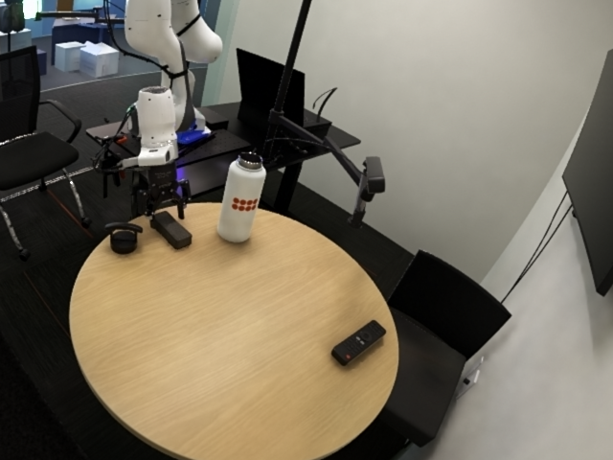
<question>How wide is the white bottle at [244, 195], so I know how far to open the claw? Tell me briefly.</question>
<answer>Somewhere near 88 millimetres.</answer>
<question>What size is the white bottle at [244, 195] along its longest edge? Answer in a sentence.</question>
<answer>It comes to about 237 millimetres.</answer>
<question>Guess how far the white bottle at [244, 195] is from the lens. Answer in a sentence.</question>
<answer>The depth is 885 millimetres.</answer>
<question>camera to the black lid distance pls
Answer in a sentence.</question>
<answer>The depth is 849 millimetres.</answer>
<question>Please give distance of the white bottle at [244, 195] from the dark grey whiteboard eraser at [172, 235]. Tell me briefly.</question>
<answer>204 millimetres or so.</answer>
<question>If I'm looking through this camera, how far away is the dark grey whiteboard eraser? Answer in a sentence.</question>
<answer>I'd say 910 millimetres.</answer>
